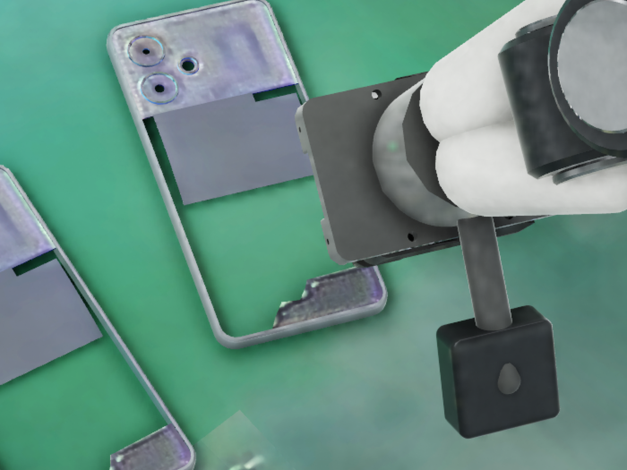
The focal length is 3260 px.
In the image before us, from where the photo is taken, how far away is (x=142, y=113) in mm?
1416

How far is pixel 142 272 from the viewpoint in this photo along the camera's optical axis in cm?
138.2

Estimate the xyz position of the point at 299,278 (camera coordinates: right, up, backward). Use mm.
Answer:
(-6, -19, -1389)

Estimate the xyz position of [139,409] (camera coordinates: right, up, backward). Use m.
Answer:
(-0.072, -0.072, -1.347)

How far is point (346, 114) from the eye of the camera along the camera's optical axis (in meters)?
1.259

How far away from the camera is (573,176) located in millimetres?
1163

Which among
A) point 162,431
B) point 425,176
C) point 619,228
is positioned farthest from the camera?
point 619,228

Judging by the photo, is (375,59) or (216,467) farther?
(375,59)

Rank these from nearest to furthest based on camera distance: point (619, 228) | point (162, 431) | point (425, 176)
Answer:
point (425, 176)
point (162, 431)
point (619, 228)

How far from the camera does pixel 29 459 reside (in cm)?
132.9

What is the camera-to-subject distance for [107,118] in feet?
4.661

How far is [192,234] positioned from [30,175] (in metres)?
0.074

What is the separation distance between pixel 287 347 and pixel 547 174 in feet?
0.768

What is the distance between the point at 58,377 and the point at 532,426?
19.9cm

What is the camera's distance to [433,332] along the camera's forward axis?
1.382 metres

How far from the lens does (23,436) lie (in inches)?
52.53

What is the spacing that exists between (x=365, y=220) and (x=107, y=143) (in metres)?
0.196

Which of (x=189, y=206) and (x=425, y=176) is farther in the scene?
(x=189, y=206)

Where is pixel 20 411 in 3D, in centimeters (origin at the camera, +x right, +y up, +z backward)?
(-12.1, -7.3, -134.0)

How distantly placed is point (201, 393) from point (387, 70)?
0.615ft

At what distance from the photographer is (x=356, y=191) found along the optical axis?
1.256 meters

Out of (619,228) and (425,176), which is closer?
(425,176)

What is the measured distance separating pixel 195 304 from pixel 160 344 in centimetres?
2.5
